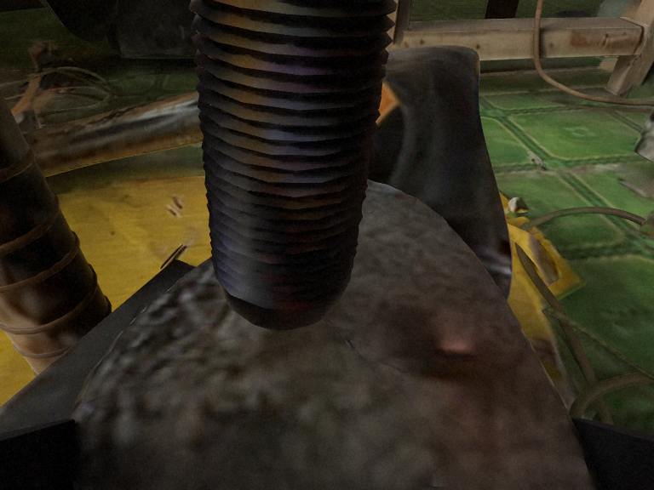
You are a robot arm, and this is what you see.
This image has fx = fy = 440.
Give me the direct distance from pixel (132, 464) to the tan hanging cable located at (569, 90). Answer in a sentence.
The distance of pixel (132, 464) from the tan hanging cable located at (569, 90) is about 63.9 cm.
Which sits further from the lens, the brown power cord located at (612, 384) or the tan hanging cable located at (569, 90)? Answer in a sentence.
Of the tan hanging cable located at (569, 90) and the brown power cord located at (612, 384), the camera is farther from the tan hanging cable.
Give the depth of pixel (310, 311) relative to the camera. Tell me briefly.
The camera sees pixel (310, 311) at a depth of 5.6 cm.
